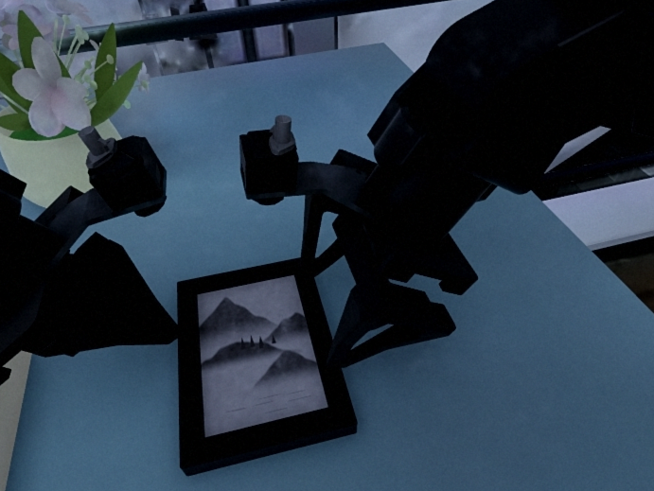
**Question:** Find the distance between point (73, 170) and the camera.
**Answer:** 43.8 cm

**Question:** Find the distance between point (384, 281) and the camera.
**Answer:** 22.6 cm

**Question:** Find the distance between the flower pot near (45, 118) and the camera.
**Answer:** 40.3 cm

